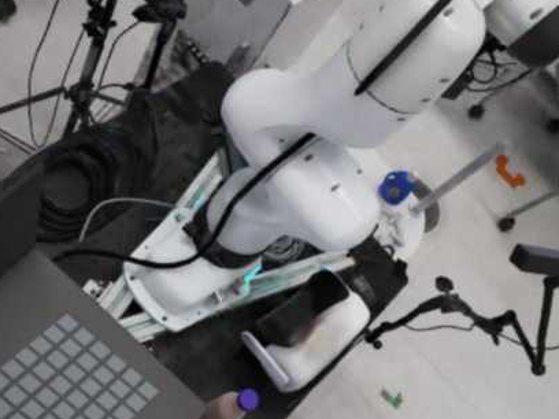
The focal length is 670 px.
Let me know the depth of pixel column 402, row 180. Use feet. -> 5 ft
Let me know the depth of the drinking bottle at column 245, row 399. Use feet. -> 3 ft
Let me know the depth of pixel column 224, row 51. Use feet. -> 5 ft
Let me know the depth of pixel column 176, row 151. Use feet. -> 4 ft
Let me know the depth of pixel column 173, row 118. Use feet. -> 4 ft
